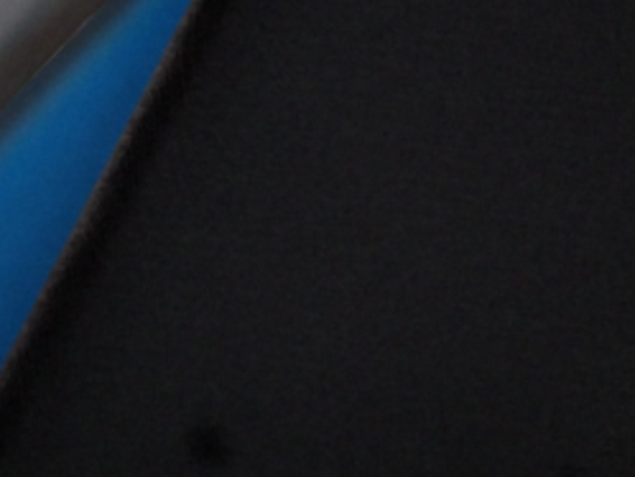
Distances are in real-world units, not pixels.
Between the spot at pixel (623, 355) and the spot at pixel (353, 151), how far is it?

0.028m

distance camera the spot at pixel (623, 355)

0.111m

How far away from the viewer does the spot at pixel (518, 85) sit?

0.121m

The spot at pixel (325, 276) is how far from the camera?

0.114m

